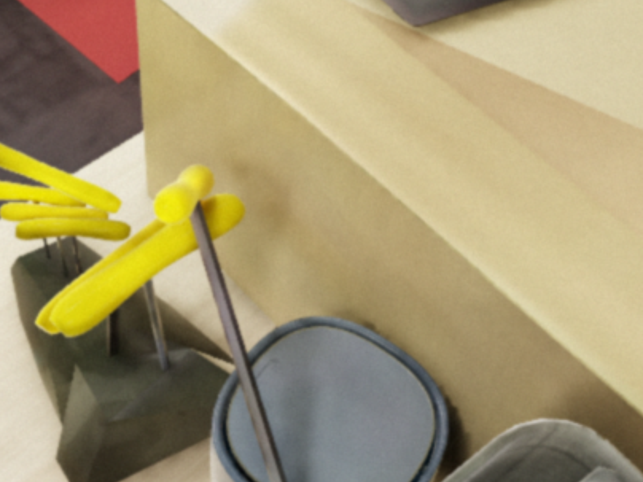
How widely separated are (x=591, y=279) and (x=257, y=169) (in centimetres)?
27.8

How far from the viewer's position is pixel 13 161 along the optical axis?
2.061ft

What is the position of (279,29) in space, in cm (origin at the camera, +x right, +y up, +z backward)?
(-2.2, 11.0, -57.2)

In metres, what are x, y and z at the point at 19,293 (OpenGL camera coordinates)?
(-0.229, -0.040, -0.838)

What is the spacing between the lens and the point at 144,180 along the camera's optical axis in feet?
3.012

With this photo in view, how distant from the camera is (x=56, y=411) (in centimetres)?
79.7

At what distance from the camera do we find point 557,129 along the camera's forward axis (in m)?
0.556

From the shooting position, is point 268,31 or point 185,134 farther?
point 185,134

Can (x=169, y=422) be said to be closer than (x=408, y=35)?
No

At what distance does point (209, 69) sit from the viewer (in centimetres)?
69.0

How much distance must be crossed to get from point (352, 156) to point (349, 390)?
20.0 centimetres

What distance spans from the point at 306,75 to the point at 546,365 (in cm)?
19.3

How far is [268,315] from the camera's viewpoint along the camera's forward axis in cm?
85.4

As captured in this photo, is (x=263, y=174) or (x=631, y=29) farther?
(x=263, y=174)

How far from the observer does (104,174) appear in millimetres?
918

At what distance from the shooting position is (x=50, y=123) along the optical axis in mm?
2014

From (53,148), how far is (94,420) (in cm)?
131.7
